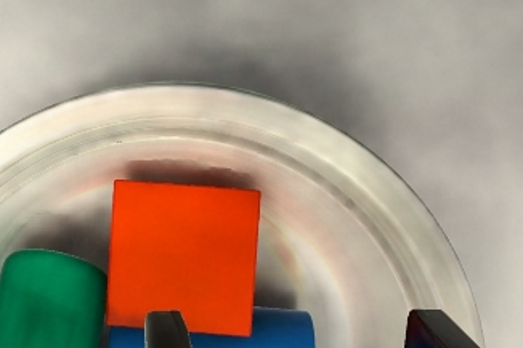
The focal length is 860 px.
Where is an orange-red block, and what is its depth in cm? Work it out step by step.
Pixel: (166, 239)
Opposite edges: (109, 252), (256, 263)
Size in pixels = sqrt((256 - 109)^2 + (263 - 252)^2) = 147 px
Real size ≈ 4.0 cm
Depth = focal length * real size / size in pixels = 860 * 4.0 / 147 = 23.4 cm
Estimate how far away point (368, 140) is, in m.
0.26
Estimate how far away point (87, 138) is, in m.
0.21
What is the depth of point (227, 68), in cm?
25.9
